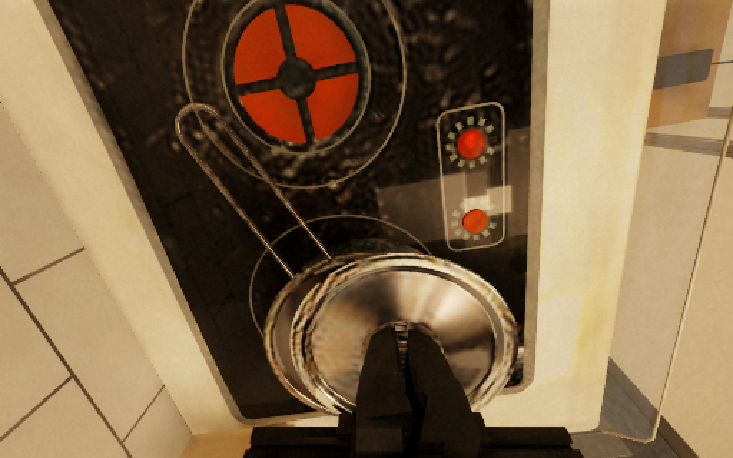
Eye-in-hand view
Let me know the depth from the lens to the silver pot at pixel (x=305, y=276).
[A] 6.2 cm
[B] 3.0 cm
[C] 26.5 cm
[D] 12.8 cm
[D] 12.8 cm

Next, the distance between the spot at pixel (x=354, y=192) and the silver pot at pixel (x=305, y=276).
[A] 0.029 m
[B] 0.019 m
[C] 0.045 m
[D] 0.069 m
[C] 0.045 m

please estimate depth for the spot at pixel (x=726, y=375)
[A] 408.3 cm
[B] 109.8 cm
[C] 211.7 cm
[B] 109.8 cm

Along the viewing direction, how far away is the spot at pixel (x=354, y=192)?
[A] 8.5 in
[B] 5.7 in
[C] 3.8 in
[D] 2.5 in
[B] 5.7 in

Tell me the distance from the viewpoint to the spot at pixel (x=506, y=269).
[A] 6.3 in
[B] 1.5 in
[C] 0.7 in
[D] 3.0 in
[A] 6.3 in

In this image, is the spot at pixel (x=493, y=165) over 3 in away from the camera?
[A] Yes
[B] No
[A] Yes

